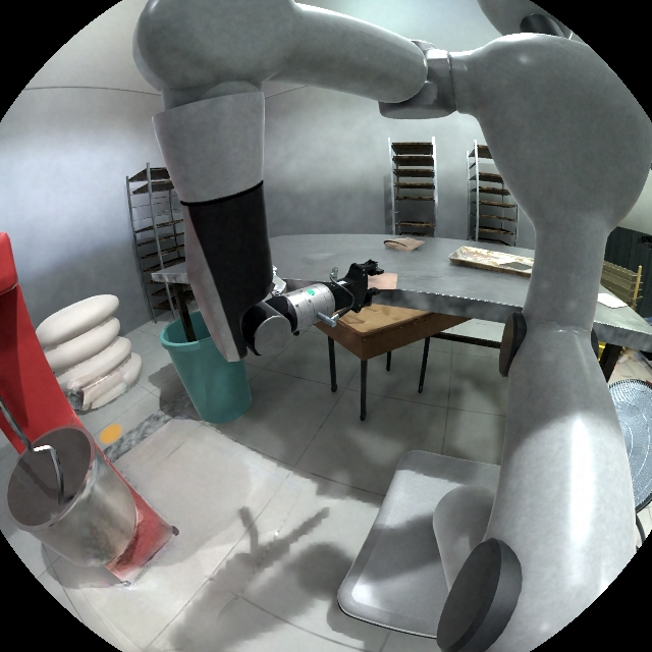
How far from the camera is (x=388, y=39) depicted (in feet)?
0.477

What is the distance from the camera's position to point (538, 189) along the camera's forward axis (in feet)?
0.713

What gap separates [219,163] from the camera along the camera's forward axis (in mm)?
158

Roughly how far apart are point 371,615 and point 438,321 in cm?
101.1

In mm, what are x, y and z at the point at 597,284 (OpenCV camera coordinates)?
(349, -53, 209)

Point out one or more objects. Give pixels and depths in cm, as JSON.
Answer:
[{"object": "stained baking tray", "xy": [467, 256], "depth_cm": 86.1}]

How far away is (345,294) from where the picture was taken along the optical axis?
1.430 ft

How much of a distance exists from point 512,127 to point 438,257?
71.8 cm

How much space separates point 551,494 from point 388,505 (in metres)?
0.612

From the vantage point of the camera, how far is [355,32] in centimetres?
12.6

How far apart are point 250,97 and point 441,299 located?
49.8cm

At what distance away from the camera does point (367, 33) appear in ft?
0.431

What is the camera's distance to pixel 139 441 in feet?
3.673

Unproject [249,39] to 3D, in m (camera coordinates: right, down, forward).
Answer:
(-0.051, -0.189, 0.094)

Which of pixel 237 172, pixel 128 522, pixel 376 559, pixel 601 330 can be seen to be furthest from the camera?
pixel 128 522

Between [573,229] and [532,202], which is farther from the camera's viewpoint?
[532,202]

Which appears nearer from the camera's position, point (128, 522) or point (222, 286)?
point (222, 286)

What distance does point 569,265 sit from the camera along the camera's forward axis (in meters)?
0.219
